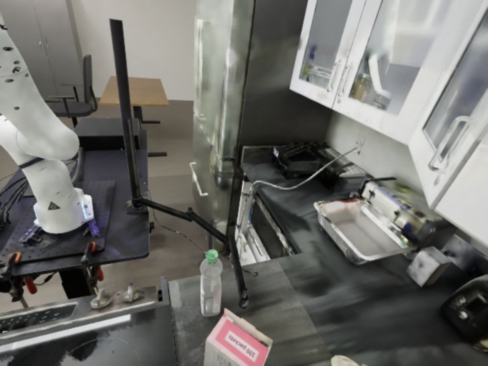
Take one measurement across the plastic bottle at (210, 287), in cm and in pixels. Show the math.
True size ≈ 5.2 cm
Edge pixels: (200, 287), (220, 287)
Apparent size = 220 - 200 = 20 px
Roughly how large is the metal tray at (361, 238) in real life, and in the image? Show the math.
True size ≈ 32.9 cm
Edge pixels: (320, 201), (388, 257)
Apparent size = sqrt((388 - 320)^2 + (257 - 201)^2) = 88 px
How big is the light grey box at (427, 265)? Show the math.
True size ≈ 13.8 cm
Edge pixels: (414, 281), (440, 251)
Apparent size = sqrt((440 - 414)^2 + (281 - 251)^2) = 40 px
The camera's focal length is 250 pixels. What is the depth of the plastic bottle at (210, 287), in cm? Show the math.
Depth = focal length * true size / apparent size = 250 * 5.2 / 20 = 65.0 cm
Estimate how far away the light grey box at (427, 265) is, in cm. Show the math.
Depth = focal length * true size / apparent size = 250 * 13.8 / 40 = 86.2 cm
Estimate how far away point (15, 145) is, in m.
0.705
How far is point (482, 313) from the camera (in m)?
0.686
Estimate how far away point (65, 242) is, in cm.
87.5
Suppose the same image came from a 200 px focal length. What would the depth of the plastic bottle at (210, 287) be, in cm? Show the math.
Depth = focal length * true size / apparent size = 200 * 5.2 / 20 = 52.0 cm
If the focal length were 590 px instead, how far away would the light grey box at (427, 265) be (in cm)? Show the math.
Depth = focal length * true size / apparent size = 590 * 13.8 / 40 = 203.6 cm
